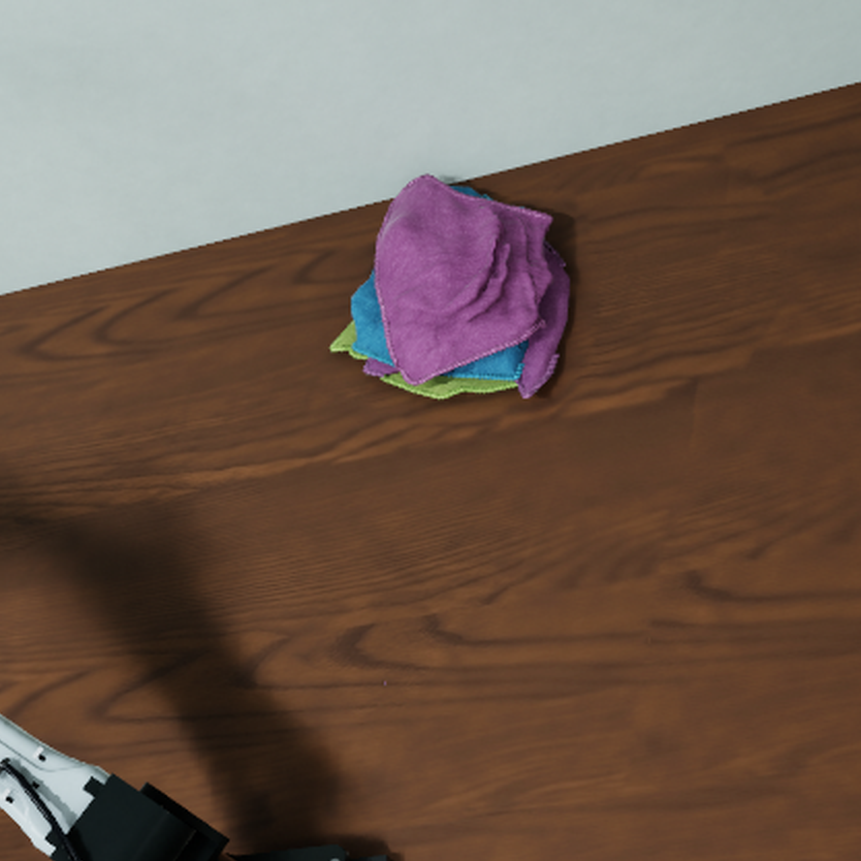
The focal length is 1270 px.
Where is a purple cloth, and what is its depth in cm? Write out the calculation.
Location: (455, 288)
Edge pixels: (374, 279), (552, 279)
Apparent span = 552 - 374 = 178 px
Actual span ≈ 17.9 cm
Distance = focal length × actual span / apparent span = 1270 × 17.9 / 178 = 127.7 cm
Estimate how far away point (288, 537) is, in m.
1.181
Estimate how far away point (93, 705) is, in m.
1.138
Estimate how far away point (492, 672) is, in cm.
103.9
